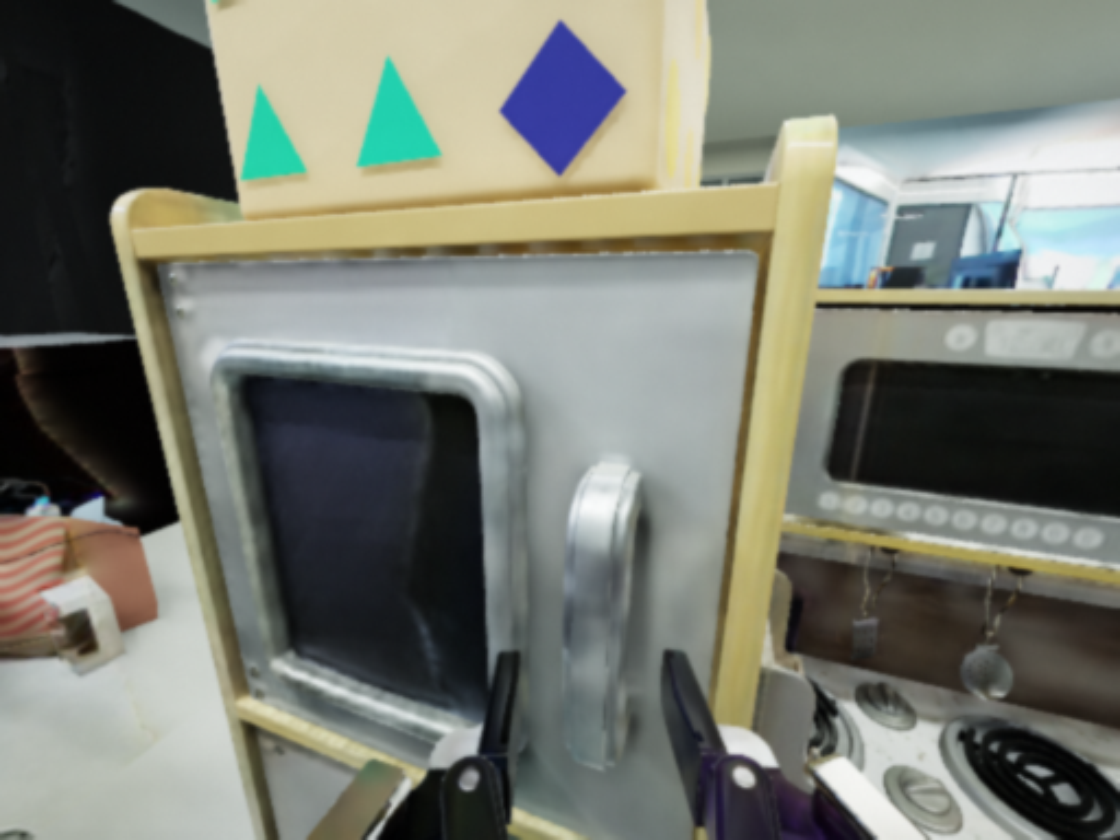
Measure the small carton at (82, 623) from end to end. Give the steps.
Actual size ≈ 24.9 cm
Opposite edges: (69, 582), (97, 666)
Size in pixels = √((97 - 69)² + (666 - 582)²) = 89 px
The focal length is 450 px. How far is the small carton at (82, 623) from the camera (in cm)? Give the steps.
Distance = focal length · actual size / size in pixels = 450 · 24.9 / 89 = 125.9 cm
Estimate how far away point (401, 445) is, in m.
0.174
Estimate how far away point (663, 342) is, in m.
0.131
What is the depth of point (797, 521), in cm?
35.2
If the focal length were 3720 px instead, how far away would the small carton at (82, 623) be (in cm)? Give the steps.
Distance = focal length · actual size / size in pixels = 3720 · 24.9 / 89 = 1040.8 cm
